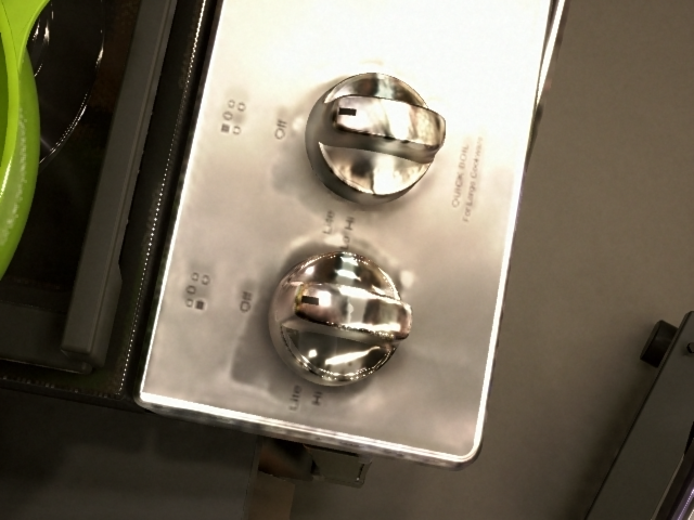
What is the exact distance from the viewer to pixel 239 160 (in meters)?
0.47

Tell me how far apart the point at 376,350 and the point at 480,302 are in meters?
0.06

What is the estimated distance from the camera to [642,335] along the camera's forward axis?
1.40 metres

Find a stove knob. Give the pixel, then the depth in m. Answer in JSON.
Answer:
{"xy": [367, 113], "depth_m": 0.451}

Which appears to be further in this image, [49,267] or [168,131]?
[49,267]

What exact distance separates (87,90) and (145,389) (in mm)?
144

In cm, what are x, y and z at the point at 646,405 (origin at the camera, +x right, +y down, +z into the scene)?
(31.9, 15.5, 131.6)

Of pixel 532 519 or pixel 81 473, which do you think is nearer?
pixel 81 473

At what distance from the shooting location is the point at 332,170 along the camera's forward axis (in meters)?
0.47

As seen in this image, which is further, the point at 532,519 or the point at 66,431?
the point at 532,519

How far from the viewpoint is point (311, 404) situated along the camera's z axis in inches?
18.42

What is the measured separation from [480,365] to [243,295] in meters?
0.10

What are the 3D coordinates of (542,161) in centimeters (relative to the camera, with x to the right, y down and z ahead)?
(22.8, -11.4, 144.1)

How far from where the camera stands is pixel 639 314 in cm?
140.4

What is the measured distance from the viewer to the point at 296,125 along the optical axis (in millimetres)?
482

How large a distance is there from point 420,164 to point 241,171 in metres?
0.07

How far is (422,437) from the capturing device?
1.567ft

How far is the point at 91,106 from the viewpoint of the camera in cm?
52.4
